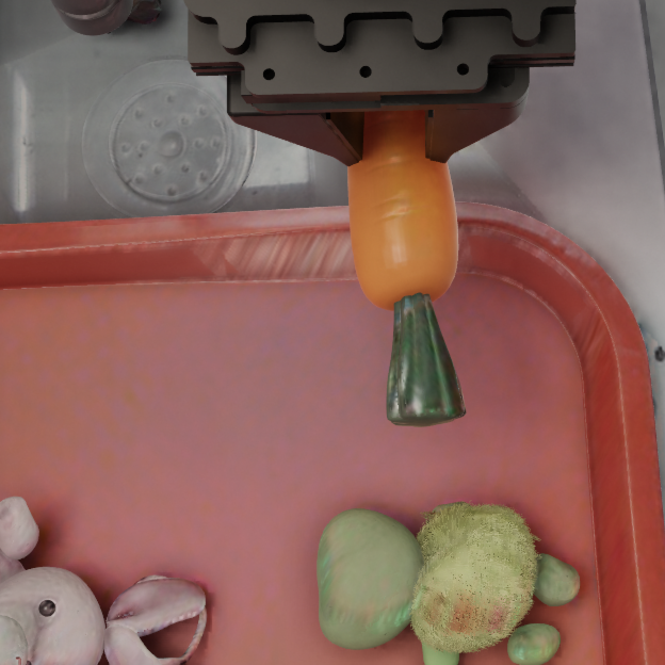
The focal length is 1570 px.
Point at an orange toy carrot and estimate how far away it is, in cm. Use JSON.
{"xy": [399, 216], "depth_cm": 38.8}
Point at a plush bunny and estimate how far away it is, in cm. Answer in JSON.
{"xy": [34, 620], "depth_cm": 42.8}
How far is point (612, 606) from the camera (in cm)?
45.9
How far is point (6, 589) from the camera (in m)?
0.432
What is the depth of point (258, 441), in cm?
47.4
